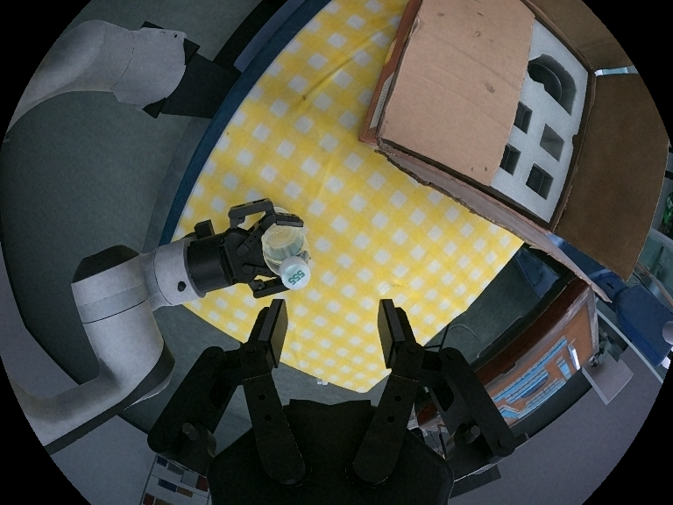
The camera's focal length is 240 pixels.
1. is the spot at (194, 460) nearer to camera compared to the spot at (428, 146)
Yep
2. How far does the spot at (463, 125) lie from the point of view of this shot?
Approx. 8.8 inches
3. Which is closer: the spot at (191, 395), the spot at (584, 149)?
The spot at (191, 395)
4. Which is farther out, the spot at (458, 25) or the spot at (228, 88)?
The spot at (228, 88)
